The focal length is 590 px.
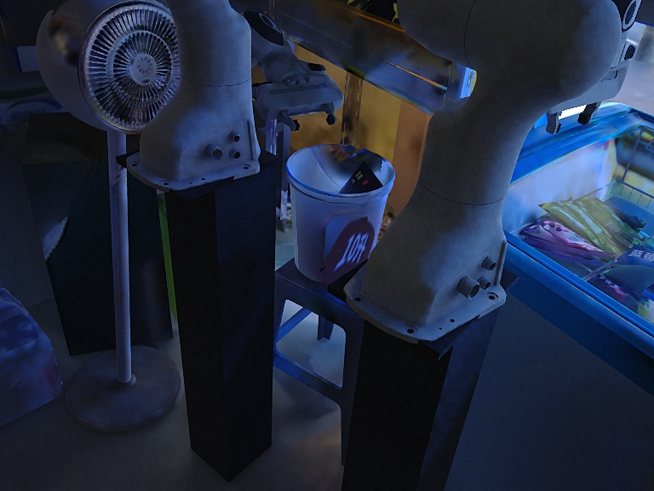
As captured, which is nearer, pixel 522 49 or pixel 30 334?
pixel 522 49

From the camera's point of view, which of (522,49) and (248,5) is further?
(248,5)

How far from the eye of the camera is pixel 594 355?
86.8 centimetres

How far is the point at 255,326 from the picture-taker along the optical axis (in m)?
1.233

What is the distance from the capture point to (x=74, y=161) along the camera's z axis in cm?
141.5

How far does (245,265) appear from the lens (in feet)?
3.668

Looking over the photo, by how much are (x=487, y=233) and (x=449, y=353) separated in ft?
0.551

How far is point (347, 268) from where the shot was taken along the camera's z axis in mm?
1323

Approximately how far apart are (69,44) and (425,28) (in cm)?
62.5

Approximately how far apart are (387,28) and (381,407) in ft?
2.460

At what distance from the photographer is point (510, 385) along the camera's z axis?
103.9 centimetres

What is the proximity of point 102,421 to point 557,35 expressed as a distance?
4.631 ft

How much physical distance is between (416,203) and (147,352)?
1229 mm

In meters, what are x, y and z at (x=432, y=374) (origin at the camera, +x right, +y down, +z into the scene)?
(0.143, 0.176, 0.800)

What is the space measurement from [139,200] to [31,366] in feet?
1.558

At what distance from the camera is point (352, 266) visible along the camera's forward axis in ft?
4.344

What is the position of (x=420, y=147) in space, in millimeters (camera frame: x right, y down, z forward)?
(340, -359, 2148)

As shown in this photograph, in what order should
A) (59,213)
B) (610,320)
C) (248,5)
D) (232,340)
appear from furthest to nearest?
(248,5) > (59,213) > (232,340) > (610,320)

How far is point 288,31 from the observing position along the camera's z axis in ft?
4.756

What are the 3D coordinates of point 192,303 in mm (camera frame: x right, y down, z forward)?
(-262, 114, 1182)

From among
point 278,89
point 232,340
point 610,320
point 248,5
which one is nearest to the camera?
point 610,320

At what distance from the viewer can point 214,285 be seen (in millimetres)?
1098

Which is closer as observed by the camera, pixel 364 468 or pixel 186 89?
pixel 186 89
